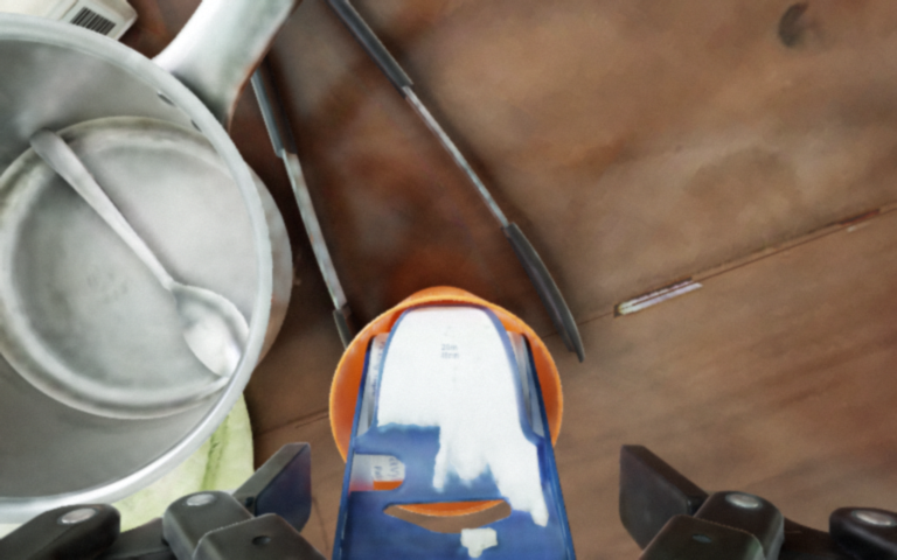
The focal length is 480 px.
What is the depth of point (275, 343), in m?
0.240
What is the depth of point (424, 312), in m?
0.153
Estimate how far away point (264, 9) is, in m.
0.144
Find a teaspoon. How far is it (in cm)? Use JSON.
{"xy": [196, 317], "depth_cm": 21.9}
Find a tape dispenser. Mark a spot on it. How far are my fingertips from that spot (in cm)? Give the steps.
Where the fingertips would meet: at (463, 460), depth ~ 14.6 cm
Tape dispenser: at (451, 372), depth ~ 13.3 cm
Forward = object depth - fingertip depth = 13.3 - 14.6 = -1.3 cm
Right of the fingertips ~ -0.4 cm
Down from the fingertips ~ -2.9 cm
Distance = sqrt(forward**2 + right**2 + down**2) = sqrt((-1.3)**2 + (-0.4)**2 + (-2.9)**2) = 3.2 cm
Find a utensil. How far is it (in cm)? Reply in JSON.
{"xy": [382, 55], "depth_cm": 19.9}
